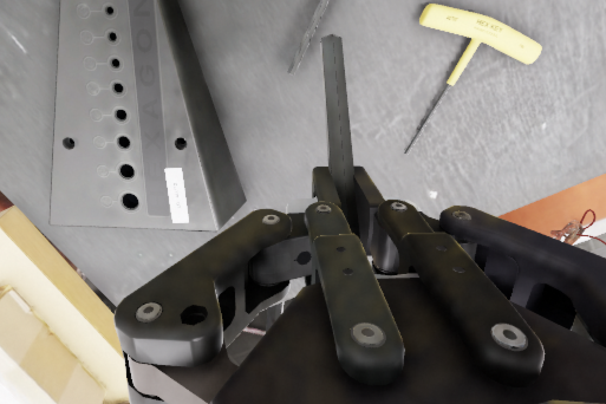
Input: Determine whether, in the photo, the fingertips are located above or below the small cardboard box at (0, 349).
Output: above
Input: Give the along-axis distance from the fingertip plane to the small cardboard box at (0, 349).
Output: ~0.094 m
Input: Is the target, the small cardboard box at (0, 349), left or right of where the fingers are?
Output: left
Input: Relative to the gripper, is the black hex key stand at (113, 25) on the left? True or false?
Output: true
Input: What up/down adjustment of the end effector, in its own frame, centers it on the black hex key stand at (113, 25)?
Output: up by 0.065 m
